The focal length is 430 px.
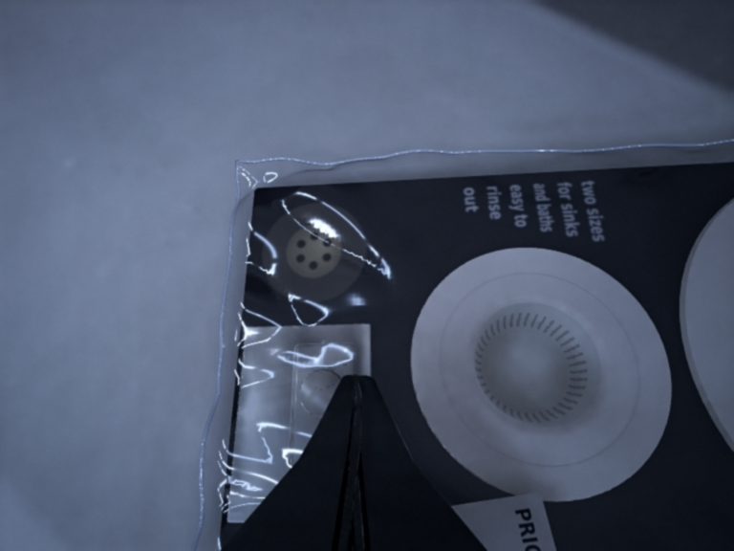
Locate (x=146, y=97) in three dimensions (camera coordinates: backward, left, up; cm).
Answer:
(-17.4, 8.9, 7.2)

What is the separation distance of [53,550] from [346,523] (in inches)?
4.62

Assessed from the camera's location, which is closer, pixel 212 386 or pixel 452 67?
pixel 212 386

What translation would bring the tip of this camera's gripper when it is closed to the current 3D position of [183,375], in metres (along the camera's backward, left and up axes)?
(-0.036, 0.054, -0.003)

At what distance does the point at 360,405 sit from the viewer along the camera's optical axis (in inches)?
3.20

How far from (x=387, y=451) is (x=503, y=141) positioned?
135 millimetres

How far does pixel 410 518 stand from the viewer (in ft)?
0.168

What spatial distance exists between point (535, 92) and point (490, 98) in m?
0.018

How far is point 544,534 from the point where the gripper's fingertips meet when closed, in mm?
54

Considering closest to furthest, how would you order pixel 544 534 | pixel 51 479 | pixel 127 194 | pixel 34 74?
pixel 544 534
pixel 51 479
pixel 127 194
pixel 34 74

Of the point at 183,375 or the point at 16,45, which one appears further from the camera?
the point at 16,45

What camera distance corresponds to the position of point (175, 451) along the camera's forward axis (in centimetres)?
12.6

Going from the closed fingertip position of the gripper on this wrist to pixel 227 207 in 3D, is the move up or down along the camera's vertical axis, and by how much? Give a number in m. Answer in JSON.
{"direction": "up", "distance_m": 0.053}

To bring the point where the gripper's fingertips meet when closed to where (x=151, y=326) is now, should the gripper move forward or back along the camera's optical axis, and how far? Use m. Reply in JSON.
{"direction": "forward", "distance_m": 0.042}

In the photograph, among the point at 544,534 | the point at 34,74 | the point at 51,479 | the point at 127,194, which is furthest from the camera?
the point at 34,74

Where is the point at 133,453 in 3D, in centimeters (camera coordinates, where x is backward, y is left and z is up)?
(-12.6, 6.9, -5.3)

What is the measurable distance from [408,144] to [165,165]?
93 mm

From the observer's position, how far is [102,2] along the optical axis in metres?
0.193

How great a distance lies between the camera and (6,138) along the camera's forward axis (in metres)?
0.167

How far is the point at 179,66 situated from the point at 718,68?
0.223 metres

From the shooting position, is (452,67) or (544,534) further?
(452,67)

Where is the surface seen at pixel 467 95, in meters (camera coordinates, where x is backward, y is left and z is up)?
(-0.172, -0.041, 0.072)

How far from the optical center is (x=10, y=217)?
0.155 metres

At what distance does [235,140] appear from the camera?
0.166 meters

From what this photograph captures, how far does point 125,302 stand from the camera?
0.469ft

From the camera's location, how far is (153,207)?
0.156 metres

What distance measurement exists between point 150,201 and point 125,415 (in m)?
0.075
